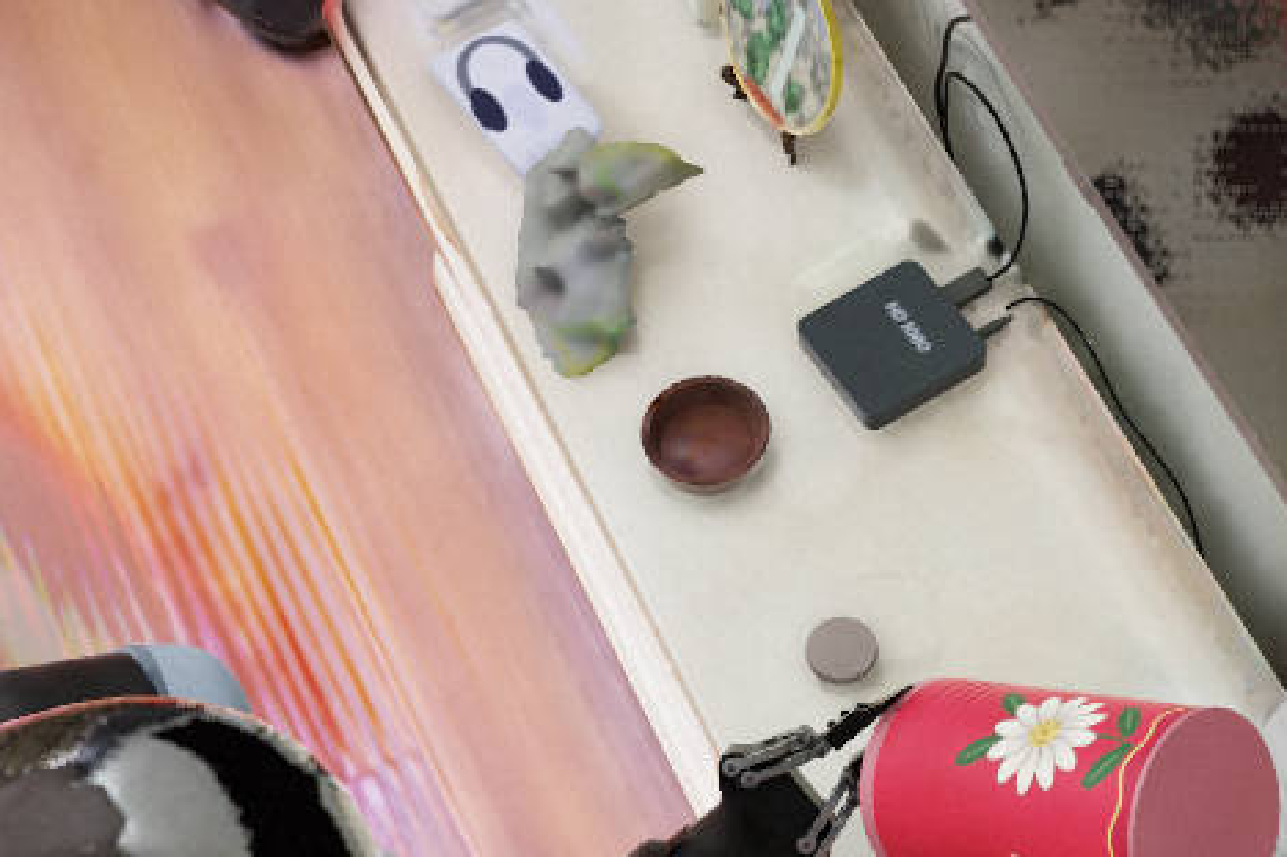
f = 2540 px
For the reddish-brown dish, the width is 0.1 metres.
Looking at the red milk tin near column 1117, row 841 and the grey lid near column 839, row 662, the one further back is the grey lid.
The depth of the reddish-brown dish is 1.8 metres.
